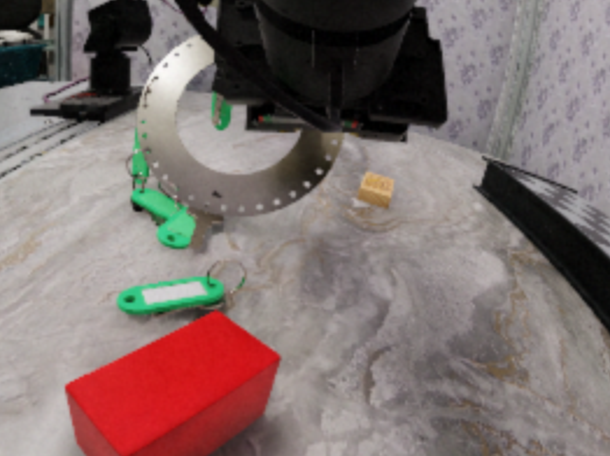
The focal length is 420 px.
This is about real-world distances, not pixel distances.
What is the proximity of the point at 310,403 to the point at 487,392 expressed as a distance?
0.302 ft

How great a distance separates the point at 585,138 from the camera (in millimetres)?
629

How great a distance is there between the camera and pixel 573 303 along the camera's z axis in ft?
0.966

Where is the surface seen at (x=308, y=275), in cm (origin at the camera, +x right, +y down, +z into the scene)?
(0.2, 2.6, 23.3)

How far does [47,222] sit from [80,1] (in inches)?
31.84

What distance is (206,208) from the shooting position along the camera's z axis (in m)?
0.260

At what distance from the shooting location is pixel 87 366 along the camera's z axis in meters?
0.135

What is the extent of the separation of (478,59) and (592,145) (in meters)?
0.335

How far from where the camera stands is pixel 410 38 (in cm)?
17.9

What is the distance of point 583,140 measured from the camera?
0.636 metres

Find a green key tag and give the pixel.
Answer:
(194,296)

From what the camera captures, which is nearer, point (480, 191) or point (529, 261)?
point (529, 261)

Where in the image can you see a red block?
(133, 429)

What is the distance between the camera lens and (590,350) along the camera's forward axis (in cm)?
23.7

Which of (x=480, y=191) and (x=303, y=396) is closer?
(x=303, y=396)

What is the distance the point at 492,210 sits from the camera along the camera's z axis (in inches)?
18.04

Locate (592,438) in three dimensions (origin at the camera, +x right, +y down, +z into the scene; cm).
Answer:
(15.6, 9.4, 16.2)

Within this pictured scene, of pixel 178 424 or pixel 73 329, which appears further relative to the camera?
pixel 73 329

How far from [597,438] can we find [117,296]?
255 mm
